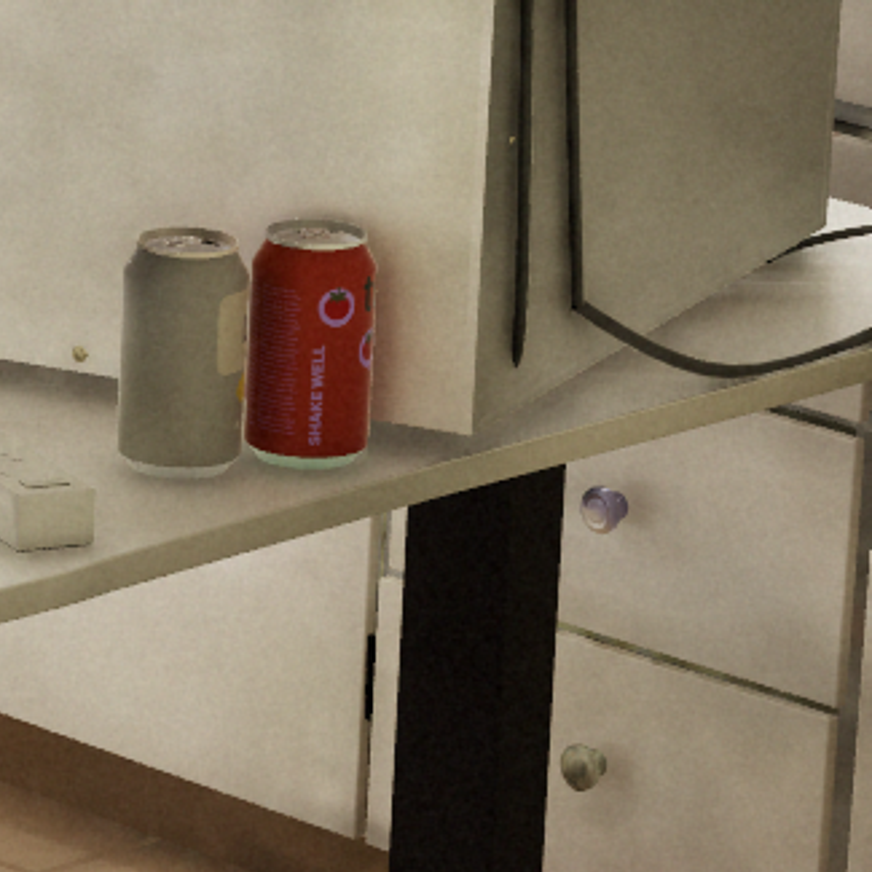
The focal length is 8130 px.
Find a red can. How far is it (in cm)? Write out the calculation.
Position in the image: (285, 363)
Edges: (304, 469), (316, 220)
Apparent size = √((316 - 304)² + (469 - 220)²) = 249 px
True size ≈ 13.3 cm
Depth = focal length · true size / apparent size = 8130 · 13.3 / 249 = 434.3 cm
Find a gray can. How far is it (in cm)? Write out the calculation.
Position in the image: (210, 293)
Edges: (177, 477), (188, 228)
Apparent size = √((188 - 177)² + (477 - 228)²) = 249 px
True size ≈ 13.2 cm
Depth = focal length · true size / apparent size = 8130 · 13.2 / 249 = 431.0 cm
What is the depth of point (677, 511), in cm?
548.1
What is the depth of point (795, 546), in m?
5.41
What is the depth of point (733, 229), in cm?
459.9
